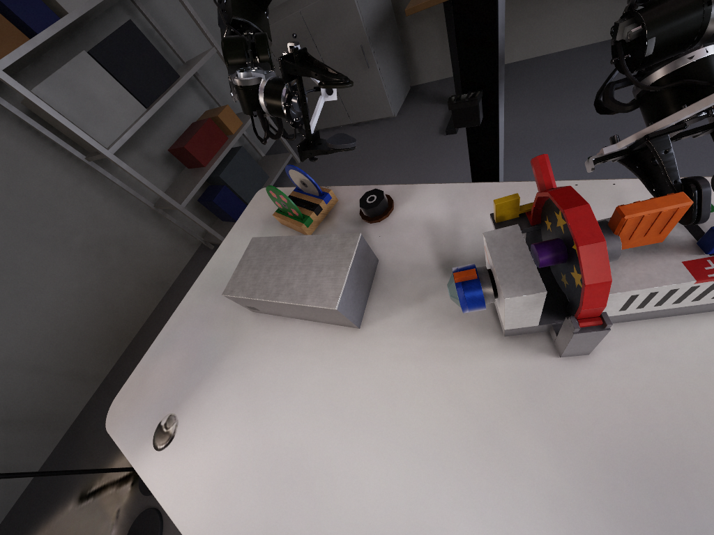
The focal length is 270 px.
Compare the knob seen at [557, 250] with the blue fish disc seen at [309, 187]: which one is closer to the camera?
the knob

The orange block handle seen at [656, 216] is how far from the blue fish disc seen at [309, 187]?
approximately 63.0 centimetres

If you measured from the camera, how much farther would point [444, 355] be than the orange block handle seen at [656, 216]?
approximately 17.2 centimetres

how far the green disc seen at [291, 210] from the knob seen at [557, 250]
approximately 57.3 centimetres

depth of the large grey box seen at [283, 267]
approximately 53.8 centimetres

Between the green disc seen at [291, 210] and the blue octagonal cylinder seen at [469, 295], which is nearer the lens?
the blue octagonal cylinder

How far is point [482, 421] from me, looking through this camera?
approximately 36.1 centimetres

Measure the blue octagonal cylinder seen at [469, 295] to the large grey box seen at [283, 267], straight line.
approximately 34.7 centimetres

